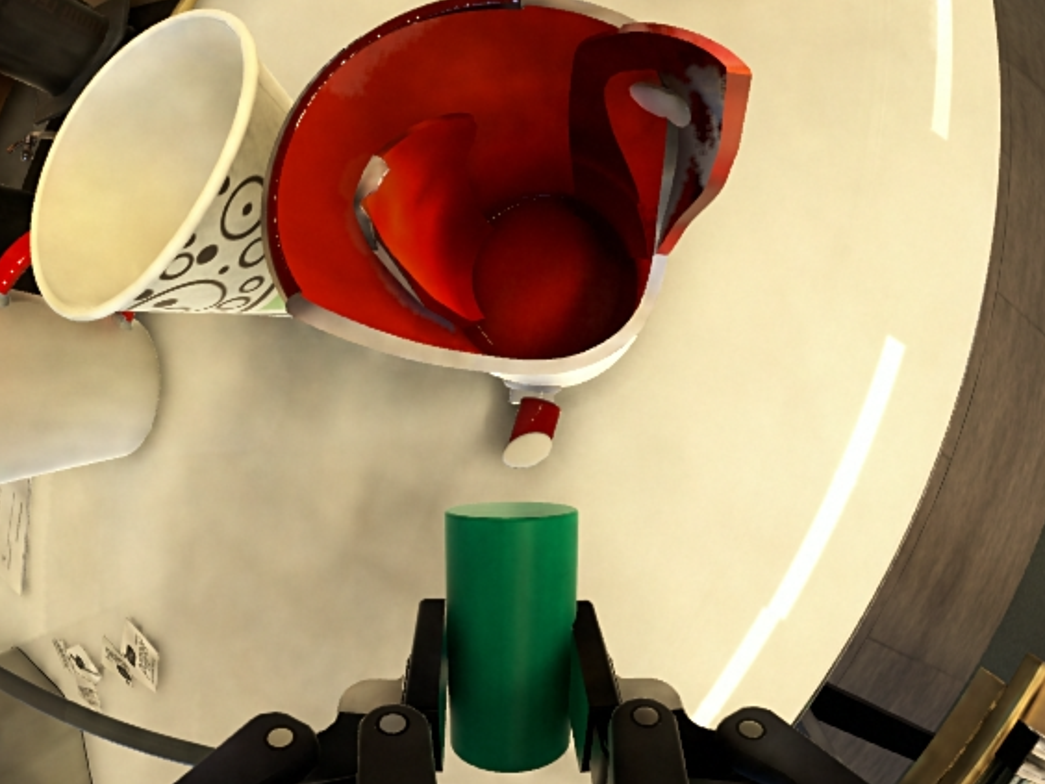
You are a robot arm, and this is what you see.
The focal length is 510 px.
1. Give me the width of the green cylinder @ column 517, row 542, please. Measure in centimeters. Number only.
2.7
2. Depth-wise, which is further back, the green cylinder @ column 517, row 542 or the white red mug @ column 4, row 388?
white red mug
